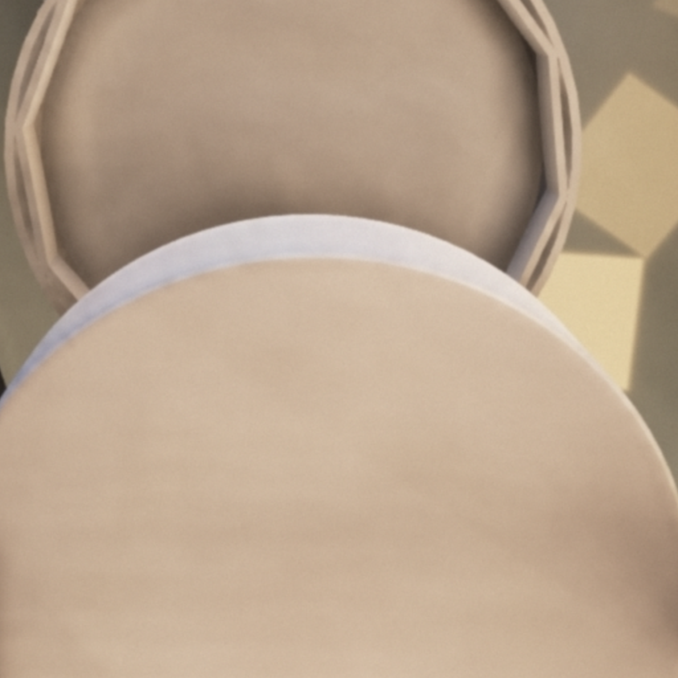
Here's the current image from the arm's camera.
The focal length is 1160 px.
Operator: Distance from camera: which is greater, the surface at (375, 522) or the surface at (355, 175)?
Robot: the surface at (355, 175)
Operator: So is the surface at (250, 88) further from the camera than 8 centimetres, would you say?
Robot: yes
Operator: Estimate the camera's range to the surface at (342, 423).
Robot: 14.6 centimetres
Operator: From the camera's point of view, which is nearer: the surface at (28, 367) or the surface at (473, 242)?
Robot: the surface at (28, 367)
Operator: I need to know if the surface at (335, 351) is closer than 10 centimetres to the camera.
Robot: no
